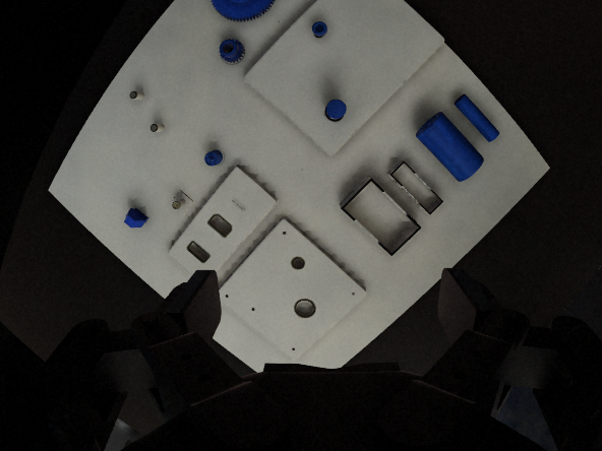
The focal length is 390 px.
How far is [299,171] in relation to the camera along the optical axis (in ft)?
1.18

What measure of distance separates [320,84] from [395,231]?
153 mm

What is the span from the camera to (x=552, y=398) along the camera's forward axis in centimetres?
8.6

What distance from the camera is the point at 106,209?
0.38m

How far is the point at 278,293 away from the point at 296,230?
6.8cm

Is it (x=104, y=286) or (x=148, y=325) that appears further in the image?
(x=104, y=286)

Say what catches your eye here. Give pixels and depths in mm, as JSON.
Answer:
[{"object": "large blue gear", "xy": [257, 2], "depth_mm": 314}, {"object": "large blue cylinder", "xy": [458, 163], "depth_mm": 317}]

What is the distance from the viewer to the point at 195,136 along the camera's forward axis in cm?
35.8

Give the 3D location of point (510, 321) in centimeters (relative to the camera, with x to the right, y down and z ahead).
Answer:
(5.7, 2.5, 9.3)

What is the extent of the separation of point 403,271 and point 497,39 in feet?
0.83

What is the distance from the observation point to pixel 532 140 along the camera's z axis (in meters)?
0.34

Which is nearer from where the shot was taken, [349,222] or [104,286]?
[349,222]

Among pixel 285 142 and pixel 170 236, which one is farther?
pixel 170 236

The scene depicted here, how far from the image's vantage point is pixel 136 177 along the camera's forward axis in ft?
1.22

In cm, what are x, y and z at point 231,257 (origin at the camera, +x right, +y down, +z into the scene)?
(-7.0, 3.2, 38.7)

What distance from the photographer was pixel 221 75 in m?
0.34

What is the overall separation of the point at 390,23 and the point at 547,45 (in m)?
0.17

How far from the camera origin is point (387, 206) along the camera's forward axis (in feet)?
1.18
